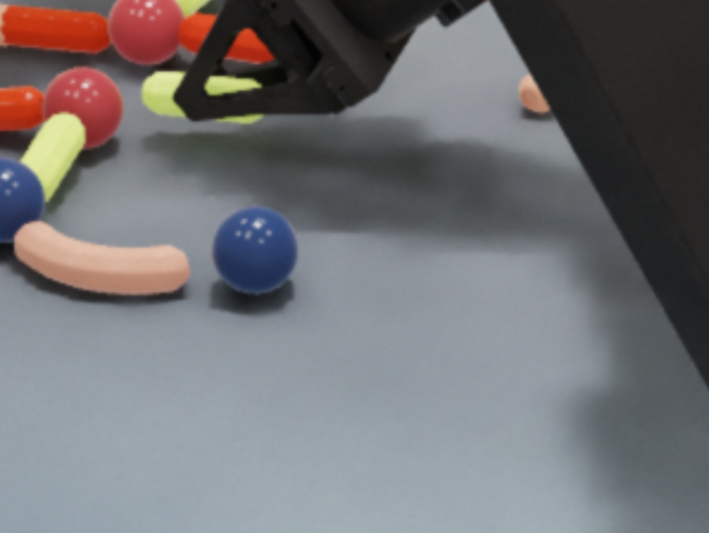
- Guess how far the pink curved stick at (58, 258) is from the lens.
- 1.45 m
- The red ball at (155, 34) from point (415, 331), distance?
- 0.26 m
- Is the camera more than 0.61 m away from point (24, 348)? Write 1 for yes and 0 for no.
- 1
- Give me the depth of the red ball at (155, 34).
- 1.61 m
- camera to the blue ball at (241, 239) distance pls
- 1.42 m
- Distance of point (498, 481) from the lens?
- 1.32 m
